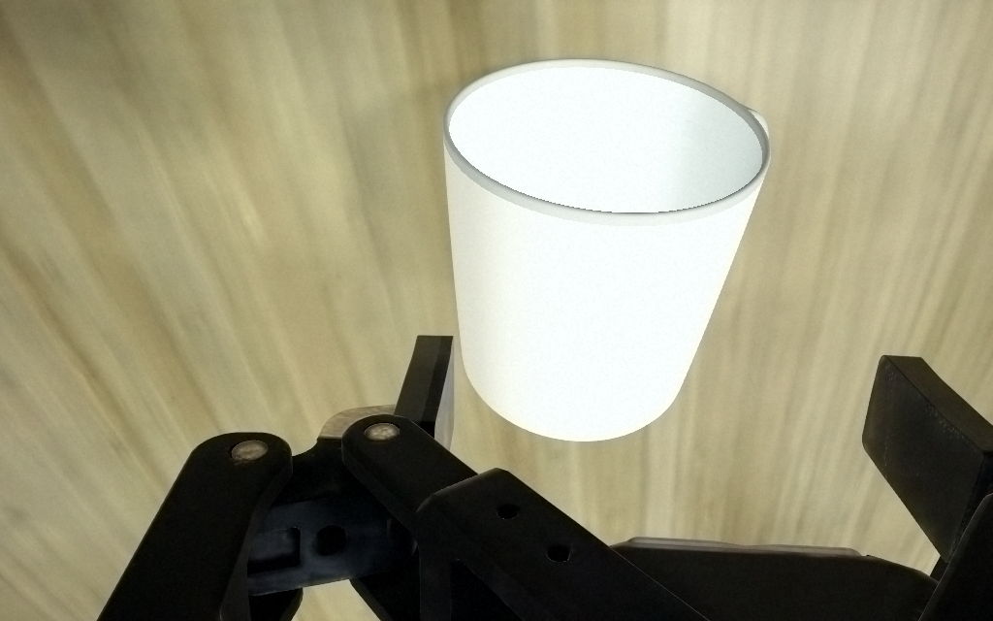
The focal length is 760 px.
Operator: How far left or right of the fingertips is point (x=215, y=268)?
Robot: About 4.7 inches left, I think.
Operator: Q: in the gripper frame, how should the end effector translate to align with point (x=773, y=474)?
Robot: The move is 3.3 inches right and 4.7 inches down.
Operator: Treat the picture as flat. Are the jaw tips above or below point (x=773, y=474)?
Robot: In the picture, the jaw tips are above point (x=773, y=474).
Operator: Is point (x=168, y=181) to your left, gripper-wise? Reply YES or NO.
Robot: YES
